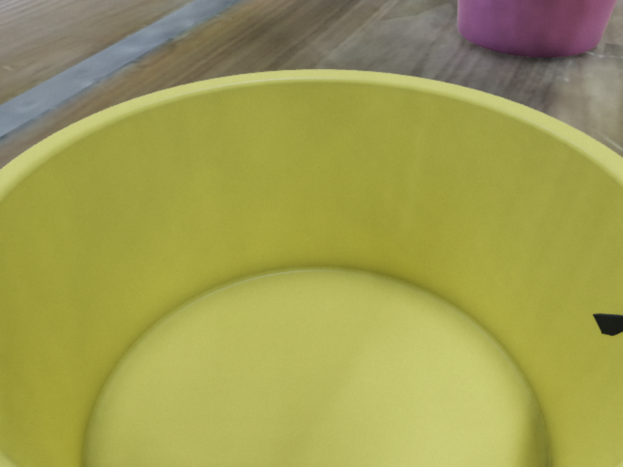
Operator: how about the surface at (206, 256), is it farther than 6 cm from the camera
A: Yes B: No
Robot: A
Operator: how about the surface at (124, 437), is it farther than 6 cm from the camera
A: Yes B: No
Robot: A
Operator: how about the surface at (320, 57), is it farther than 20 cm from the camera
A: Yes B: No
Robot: A
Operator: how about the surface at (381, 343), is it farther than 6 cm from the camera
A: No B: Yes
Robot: B
